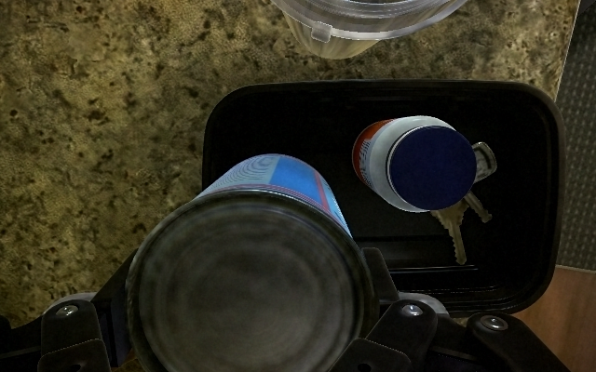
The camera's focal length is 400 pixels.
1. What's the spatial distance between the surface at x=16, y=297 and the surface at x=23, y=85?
Roughly 16.1 cm.
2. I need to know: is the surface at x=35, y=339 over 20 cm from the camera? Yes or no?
No.
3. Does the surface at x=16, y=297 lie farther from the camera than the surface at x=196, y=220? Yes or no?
Yes.
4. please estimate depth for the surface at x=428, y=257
Roughly 29.9 cm.
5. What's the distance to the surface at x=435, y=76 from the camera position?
Roughly 28.2 cm.
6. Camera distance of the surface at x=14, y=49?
Roughly 28.2 cm.
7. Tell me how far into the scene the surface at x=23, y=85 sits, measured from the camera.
Roughly 28.6 cm.
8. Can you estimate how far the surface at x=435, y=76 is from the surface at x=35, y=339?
Roughly 27.1 cm.
